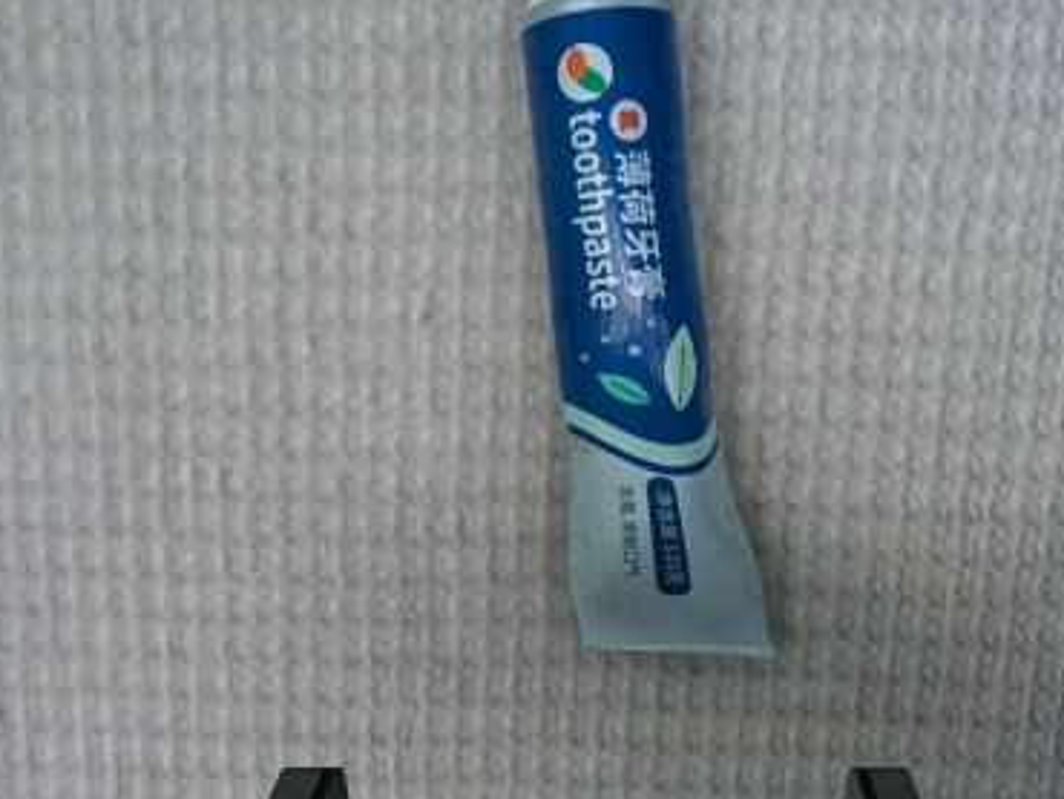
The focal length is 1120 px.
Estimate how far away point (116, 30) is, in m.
0.28
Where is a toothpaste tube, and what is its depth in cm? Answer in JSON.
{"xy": [616, 262], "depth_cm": 25.4}
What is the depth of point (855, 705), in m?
0.31
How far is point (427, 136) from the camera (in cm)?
28.3
